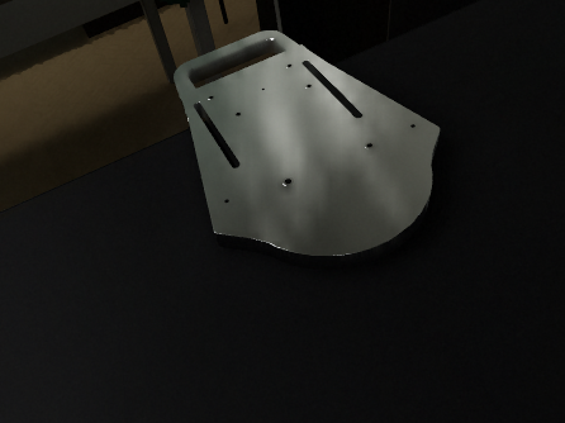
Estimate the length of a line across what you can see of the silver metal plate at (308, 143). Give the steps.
Physical span ≈ 18.3 cm
Edges: (199, 177), (424, 119)
Span in the image = √((424 − 199)² + (177 − 119)²) = 232 px
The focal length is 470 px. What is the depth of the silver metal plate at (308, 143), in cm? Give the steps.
Distance from the camera = focal length × physical span ÷ span in the image = 470 × 18.3 ÷ 232 = 37.1 cm
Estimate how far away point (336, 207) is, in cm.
33.5
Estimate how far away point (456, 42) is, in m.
0.451
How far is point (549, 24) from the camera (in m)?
0.444
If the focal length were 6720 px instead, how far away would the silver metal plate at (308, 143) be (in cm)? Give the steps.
Distance from the camera = focal length × physical span ÷ span in the image = 6720 × 18.3 ÷ 232 = 530.1 cm
